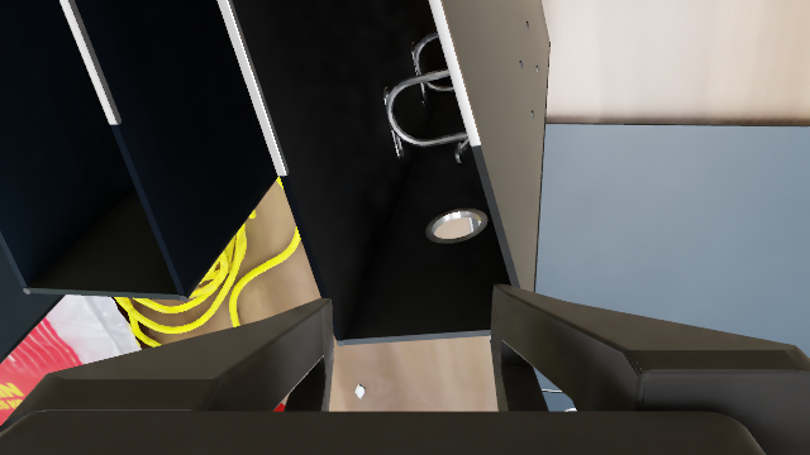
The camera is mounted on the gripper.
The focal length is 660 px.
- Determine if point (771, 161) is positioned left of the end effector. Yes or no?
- no
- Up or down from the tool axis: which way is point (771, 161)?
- down
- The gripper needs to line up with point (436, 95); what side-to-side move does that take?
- right: 0.018 m
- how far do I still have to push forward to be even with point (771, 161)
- approximately 0.324 m
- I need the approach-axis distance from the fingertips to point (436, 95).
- approximately 0.284 m
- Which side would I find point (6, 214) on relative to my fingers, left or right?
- left
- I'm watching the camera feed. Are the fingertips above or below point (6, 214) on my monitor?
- below
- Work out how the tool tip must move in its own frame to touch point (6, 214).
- left: 0.147 m; down: 0.014 m; forward: 0.103 m
